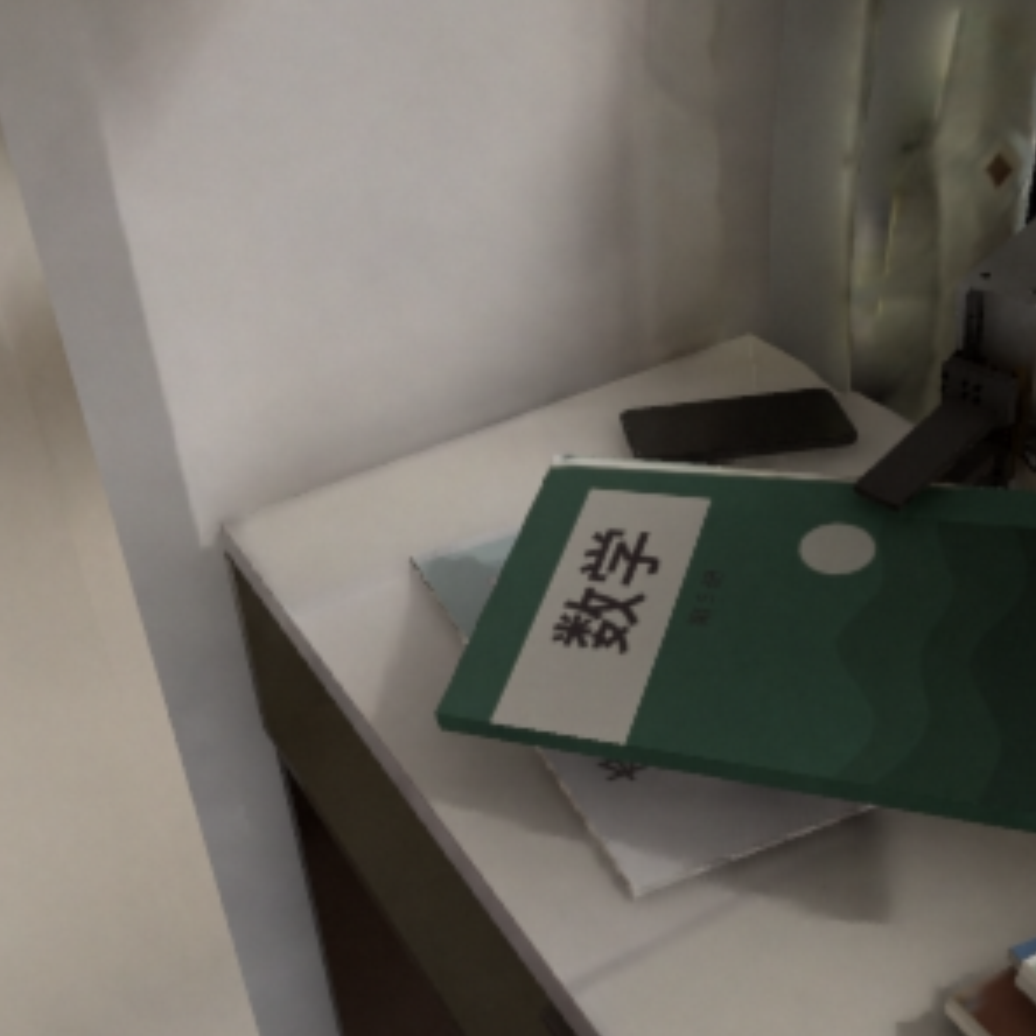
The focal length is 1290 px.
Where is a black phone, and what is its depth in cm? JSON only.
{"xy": [645, 432], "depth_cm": 86.1}
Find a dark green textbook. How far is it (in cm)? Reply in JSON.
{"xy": [757, 628], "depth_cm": 59.6}
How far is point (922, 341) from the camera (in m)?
0.840
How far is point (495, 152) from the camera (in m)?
0.799
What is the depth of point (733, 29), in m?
0.835
